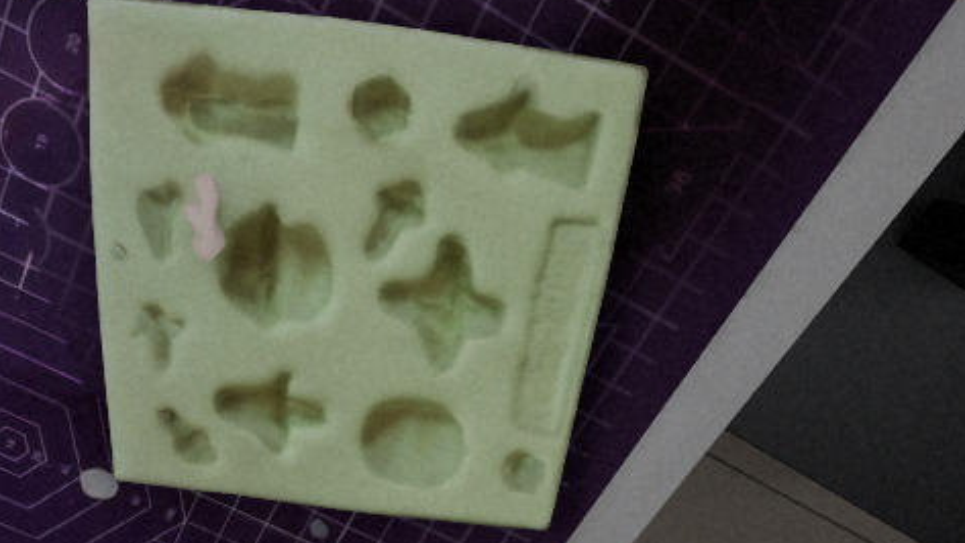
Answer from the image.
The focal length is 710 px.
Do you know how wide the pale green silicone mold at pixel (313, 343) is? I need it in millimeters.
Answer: 112 mm.
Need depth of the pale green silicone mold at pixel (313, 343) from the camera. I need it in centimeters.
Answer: 16.3 cm.
